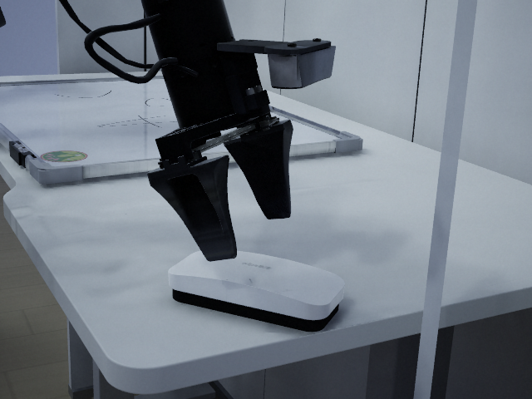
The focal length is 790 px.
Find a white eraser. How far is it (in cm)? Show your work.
Position in the image: (267, 278)
Opposite edges: (172, 266), (339, 305)
Span in pixels = sqrt((339 - 172)**2 + (305 - 266)**2) = 171 px
Actual span ~ 13.0 cm
Distance = focal length * actual span / span in pixels = 790 * 13.0 / 171 = 60.1 cm
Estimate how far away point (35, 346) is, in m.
2.092
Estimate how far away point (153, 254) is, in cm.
68.7
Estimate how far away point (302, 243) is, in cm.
72.8
